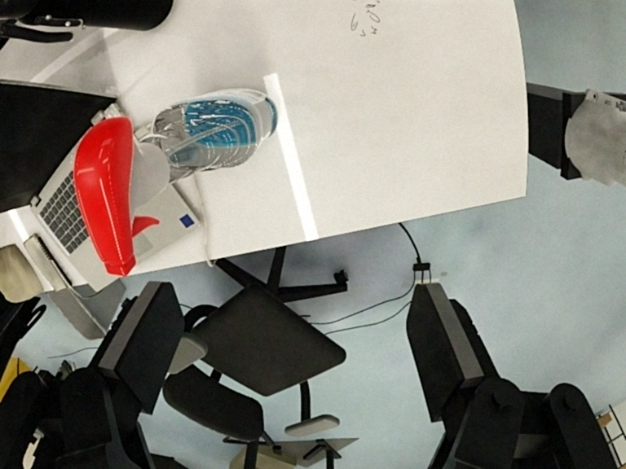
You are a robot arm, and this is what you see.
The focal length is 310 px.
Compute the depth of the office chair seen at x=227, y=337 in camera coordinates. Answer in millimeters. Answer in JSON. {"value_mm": 991}
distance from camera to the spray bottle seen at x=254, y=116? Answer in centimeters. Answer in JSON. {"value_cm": 24.8}
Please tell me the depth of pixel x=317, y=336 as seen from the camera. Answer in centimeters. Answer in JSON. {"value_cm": 100.0}
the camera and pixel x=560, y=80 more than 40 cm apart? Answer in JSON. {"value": true}
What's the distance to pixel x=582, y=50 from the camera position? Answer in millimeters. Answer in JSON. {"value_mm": 821}
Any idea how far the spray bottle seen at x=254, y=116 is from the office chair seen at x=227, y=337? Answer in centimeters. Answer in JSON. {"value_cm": 90.9}
